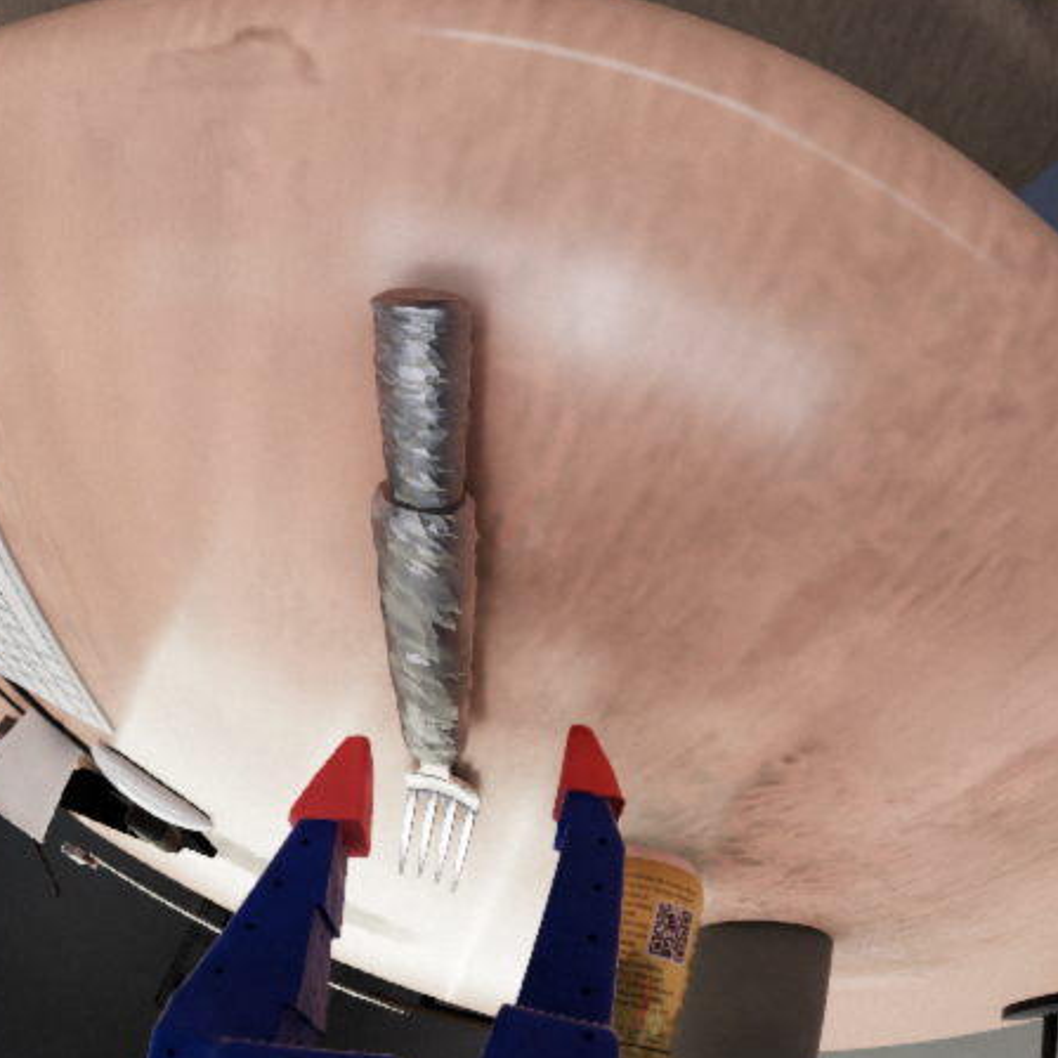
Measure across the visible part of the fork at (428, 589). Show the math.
Real span ≈ 1.8 cm
Opposite edges: (380, 591), (476, 588)
Apparent span = √((476 - 380)² + (591 - 588)²) = 96 px
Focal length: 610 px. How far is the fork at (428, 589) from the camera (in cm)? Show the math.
Distance = focal length × real span / apparent span = 610 × 1.8 / 96 = 11.4 cm
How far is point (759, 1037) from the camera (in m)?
0.181
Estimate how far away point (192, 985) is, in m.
0.077
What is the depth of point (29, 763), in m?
0.372
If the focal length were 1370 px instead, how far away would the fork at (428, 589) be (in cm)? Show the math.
Distance = focal length × real span / apparent span = 1370 × 1.8 / 96 = 25.7 cm
